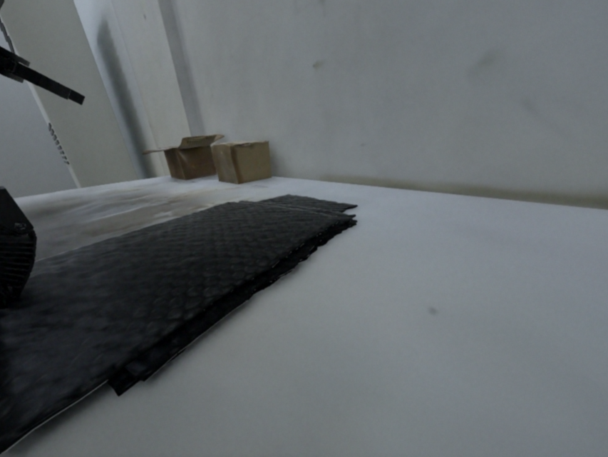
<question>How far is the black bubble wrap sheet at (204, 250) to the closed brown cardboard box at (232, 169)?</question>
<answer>435 millimetres</answer>
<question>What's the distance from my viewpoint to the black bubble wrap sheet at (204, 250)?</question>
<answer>204 millimetres</answer>
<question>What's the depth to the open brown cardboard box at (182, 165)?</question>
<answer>710 millimetres</answer>
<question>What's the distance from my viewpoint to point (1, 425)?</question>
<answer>86 millimetres</answer>
